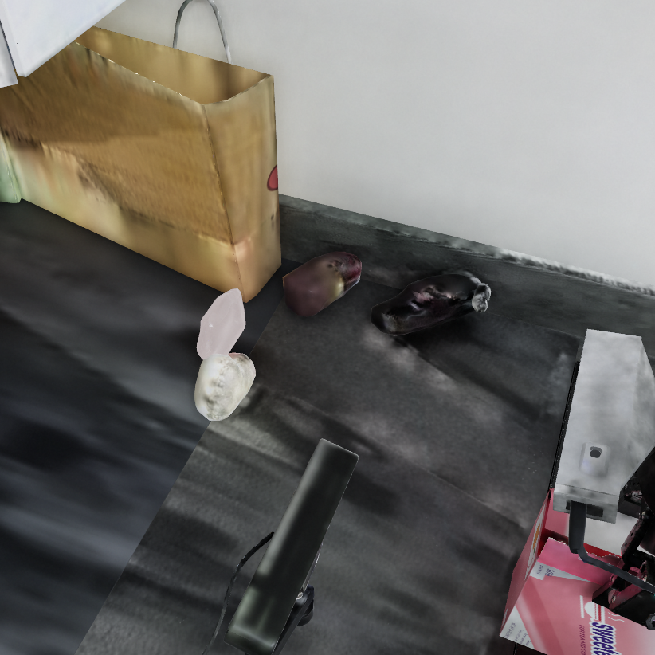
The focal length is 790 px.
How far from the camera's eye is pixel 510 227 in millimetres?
960

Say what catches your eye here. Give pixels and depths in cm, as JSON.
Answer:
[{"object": "maroon package", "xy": [315, 291], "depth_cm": 99.8}, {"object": "dark lumpy package", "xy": [470, 296], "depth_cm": 99.1}]

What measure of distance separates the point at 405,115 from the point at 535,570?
52.0 cm

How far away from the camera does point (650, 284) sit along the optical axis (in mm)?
939

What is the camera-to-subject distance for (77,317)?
3.406ft

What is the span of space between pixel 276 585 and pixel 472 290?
1.741 ft

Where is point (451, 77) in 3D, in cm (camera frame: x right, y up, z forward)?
(13.4, 27.0, 84.4)

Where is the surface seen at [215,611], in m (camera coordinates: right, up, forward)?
(-0.109, -0.277, 0.782)

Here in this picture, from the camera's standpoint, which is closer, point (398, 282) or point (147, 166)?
point (147, 166)

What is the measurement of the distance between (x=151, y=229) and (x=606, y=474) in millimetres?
756

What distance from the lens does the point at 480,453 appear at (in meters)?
0.90

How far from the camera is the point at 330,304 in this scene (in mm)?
1054

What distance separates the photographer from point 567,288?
0.96 metres

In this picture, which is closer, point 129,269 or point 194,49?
point 194,49

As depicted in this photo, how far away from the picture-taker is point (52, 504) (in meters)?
0.86

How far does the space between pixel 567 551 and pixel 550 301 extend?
459 mm

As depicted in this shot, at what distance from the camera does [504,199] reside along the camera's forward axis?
0.93 metres

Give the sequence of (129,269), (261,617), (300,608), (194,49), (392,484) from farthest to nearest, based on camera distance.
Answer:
(129,269)
(194,49)
(392,484)
(300,608)
(261,617)
